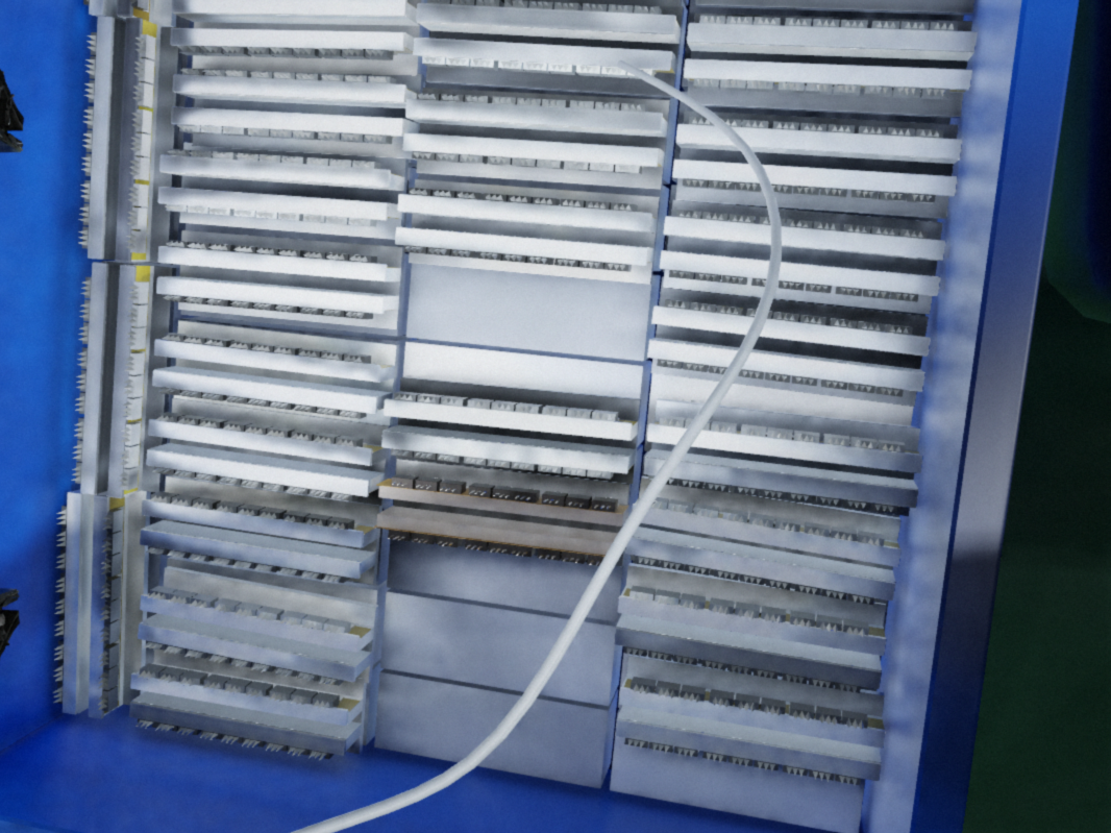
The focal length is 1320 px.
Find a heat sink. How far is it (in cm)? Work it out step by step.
Pixel: (533, 234)
Endpoints: (411, 218), (656, 240)
Size in pixels = √((656 − 411)² + (240 − 218)²) = 246 px
Physical size ≈ 11.2 cm
Distance from the camera = focal length × physical size / size in pixels = 1320 × 11.2 / 246 = 60.1 cm
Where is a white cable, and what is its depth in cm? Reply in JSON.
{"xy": [487, 745], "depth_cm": 31.4}
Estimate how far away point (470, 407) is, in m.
0.586
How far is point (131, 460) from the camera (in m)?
0.635
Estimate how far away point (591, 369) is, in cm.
59.8
